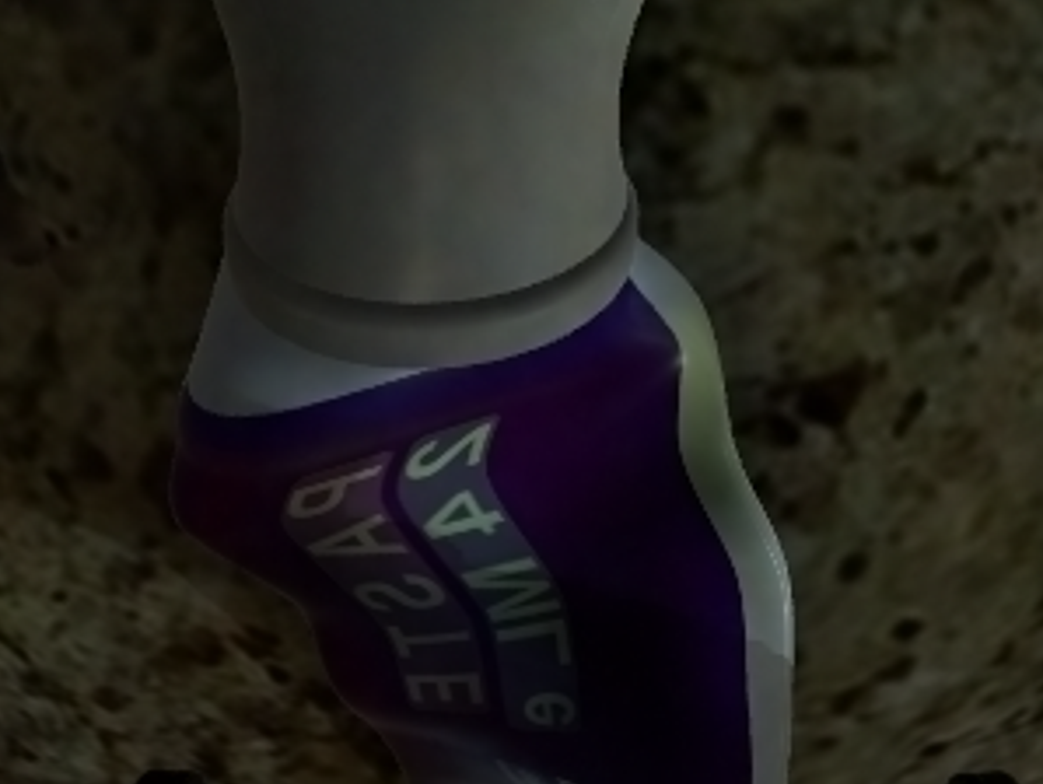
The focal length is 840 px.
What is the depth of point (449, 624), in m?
0.079
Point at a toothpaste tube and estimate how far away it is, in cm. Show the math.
Pixel: (467, 523)
Opposite edges: (252, 576), (783, 562)
Apparent size = sqrt((783 - 252)**2 + (576 - 562)**2) = 531 px
True size ~ 5.0 cm
Depth = focal length * true size / apparent size = 840 * 5.0 / 531 = 7.9 cm
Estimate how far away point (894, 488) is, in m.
0.095
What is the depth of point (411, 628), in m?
0.078
